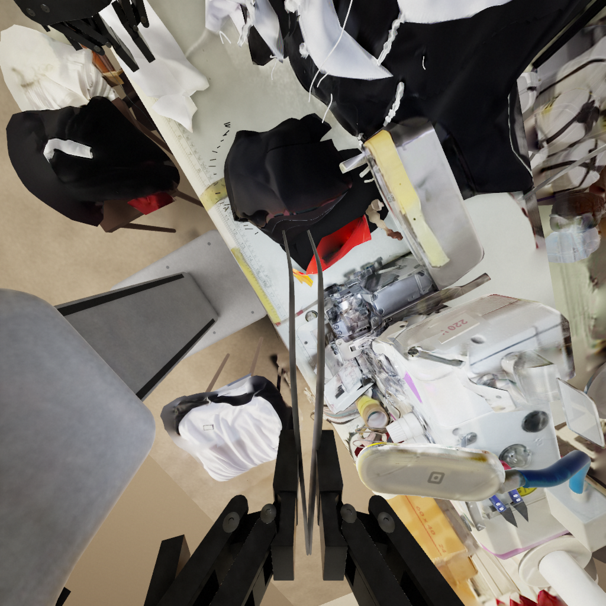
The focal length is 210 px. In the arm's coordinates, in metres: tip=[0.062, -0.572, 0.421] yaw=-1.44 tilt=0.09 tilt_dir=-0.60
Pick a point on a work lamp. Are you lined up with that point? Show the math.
Work lamp: at (439, 476)
Where the gripper would land: (293, 288)
Gap right in the picture ≈ 0.072 m
Gap up in the picture ≈ -0.039 m
Picture right, in the arm's axes = (cos(yaw), sin(yaw)) = (cos(-1.44), sin(-1.44)) = (0.130, -0.991)
Picture up, in the arm's axes = (-sin(yaw), cos(yaw)) = (0.991, 0.130)
Move = gap right × picture right + gap up × picture up = 0.072 × (0.130, -0.991) + (-0.039) × (0.991, 0.130) = (-0.029, -0.076) m
New position = tip + move = (0.062, -0.572) + (-0.029, -0.076) = (0.033, -0.648) m
Distance to move = √((-0.029)² + (-0.076)²) = 0.081 m
Lined up (within 0.02 m)? 0.081 ≥ 0.02, so no
